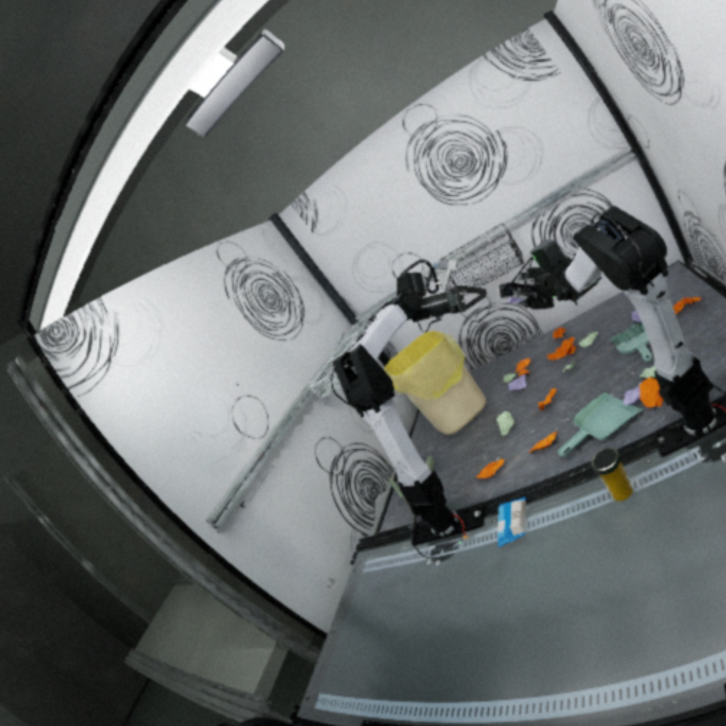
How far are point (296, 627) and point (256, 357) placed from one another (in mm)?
764

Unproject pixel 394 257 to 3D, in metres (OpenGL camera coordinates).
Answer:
(0.112, 0.386, -1.453)

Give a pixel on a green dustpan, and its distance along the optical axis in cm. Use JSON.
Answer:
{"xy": [593, 420], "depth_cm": 82.7}

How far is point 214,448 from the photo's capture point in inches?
35.91

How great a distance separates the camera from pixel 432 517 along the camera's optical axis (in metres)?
0.863

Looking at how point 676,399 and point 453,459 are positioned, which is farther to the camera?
point 453,459

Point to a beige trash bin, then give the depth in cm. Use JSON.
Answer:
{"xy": [461, 397], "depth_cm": 120.5}

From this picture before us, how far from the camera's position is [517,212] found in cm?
121.2

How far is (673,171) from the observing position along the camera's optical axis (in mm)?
799

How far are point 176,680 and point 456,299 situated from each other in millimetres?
1562

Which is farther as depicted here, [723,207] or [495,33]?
[495,33]

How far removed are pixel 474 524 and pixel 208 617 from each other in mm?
1126

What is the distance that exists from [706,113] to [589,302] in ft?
2.917

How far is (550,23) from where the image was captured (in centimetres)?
85.1

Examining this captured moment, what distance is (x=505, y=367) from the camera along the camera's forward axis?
53.45 inches

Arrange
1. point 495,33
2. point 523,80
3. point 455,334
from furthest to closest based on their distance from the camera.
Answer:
point 495,33 > point 455,334 > point 523,80

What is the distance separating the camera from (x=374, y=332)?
0.901m

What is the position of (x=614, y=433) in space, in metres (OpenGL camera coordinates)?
(0.535, -0.160, -0.750)

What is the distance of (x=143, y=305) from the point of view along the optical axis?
0.915 m
